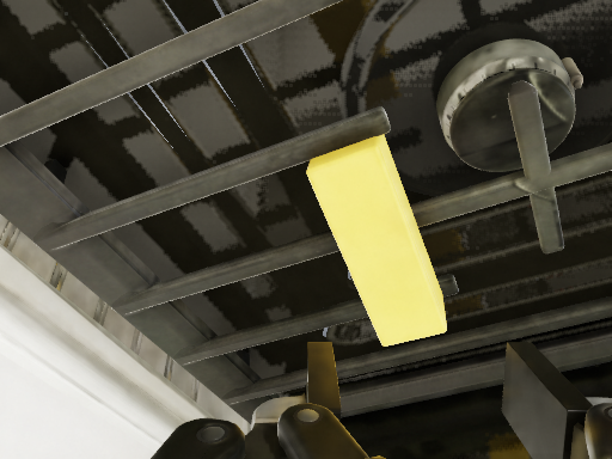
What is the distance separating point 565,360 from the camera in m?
0.319

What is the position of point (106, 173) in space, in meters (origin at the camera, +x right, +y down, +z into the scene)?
(-0.088, -0.025, 0.259)

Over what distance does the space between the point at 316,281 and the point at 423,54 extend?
0.472 feet

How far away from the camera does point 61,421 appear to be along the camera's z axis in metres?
0.354

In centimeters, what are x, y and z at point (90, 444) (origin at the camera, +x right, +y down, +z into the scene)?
(-13.7, 13.6, 37.1)

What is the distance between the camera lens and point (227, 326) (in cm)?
34.8

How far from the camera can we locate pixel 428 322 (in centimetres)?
22.5

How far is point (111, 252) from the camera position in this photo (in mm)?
253

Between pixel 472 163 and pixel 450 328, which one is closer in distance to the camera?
pixel 472 163

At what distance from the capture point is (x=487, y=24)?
0.235 meters

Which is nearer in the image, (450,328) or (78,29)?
(78,29)

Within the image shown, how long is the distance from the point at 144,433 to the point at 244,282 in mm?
169

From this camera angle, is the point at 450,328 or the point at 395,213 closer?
the point at 395,213

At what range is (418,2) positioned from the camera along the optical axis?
227 mm

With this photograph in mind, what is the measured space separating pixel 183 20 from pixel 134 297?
0.411 feet

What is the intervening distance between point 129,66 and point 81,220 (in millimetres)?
78

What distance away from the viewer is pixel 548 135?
0.248m
